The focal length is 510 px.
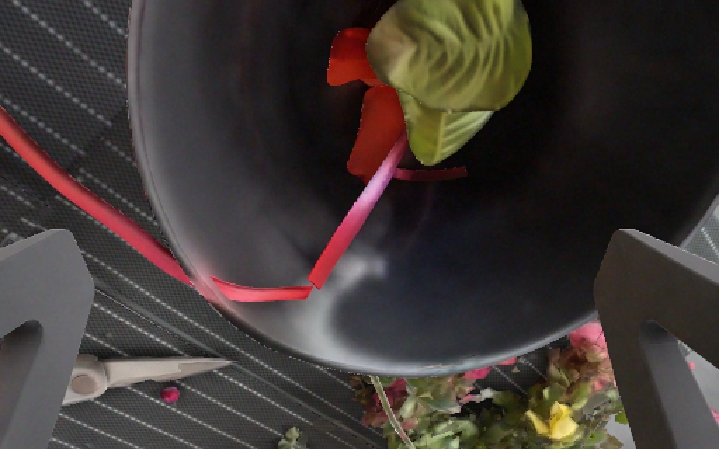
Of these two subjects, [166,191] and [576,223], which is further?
[576,223]

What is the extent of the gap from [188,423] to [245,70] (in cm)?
24.4

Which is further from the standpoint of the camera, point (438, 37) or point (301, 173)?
point (301, 173)

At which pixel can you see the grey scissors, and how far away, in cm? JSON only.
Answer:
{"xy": [131, 371], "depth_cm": 30.6}

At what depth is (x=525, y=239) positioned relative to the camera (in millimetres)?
250

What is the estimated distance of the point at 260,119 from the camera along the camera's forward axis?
0.24m

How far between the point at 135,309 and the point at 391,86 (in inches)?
7.71

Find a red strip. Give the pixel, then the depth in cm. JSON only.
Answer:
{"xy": [372, 136], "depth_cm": 24.2}

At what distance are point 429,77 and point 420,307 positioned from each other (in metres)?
0.10

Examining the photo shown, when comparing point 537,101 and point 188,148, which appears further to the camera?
point 537,101

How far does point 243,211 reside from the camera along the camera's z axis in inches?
8.12

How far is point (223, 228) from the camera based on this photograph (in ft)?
0.62

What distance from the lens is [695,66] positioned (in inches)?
7.76

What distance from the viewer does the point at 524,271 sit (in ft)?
0.79

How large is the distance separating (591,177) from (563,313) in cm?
6.6

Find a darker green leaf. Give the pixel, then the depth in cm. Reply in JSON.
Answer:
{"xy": [493, 42], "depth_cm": 22.6}

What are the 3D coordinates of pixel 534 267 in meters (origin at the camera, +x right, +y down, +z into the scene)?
(0.082, 0.020, 0.240)

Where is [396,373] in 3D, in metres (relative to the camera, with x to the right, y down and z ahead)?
(0.015, 0.060, 0.206)

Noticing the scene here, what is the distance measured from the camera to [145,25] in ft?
0.45

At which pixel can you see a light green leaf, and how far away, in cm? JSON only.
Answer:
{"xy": [427, 129], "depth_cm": 23.7}

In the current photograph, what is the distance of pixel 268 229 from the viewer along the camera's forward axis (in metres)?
0.22
